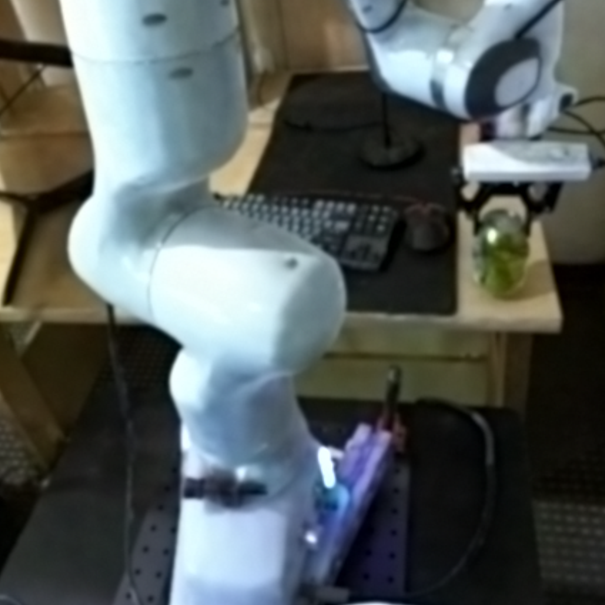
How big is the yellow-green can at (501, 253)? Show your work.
Actual size ≈ 12.6 cm
Opposite edges: (501, 208), (501, 295)
Size in pixels = 295 − 208 = 87 px
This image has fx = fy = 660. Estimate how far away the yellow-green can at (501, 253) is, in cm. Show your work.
Depth = focal length × actual size ÷ size in pixels = 660 × 12.6 ÷ 87 = 95.6 cm
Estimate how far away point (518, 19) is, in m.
0.69
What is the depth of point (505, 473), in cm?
78.1
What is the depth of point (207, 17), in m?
0.40
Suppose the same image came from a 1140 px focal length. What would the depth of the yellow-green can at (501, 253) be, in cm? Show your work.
Depth = focal length × actual size ÷ size in pixels = 1140 × 12.6 ÷ 87 = 165.1 cm
